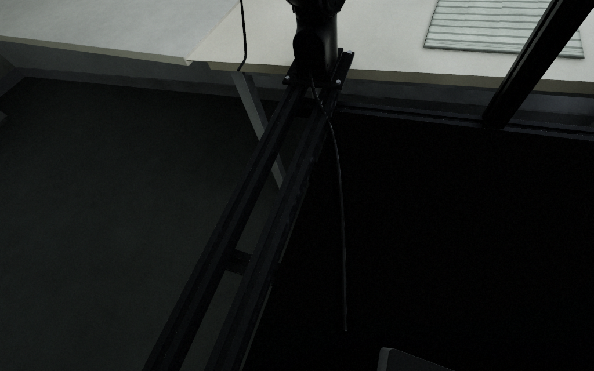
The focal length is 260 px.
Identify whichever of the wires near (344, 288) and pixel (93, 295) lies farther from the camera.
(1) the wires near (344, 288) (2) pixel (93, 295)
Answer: 2
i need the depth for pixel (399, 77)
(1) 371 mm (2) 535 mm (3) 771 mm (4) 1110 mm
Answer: 2
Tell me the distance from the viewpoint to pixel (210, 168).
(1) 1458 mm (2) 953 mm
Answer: 1
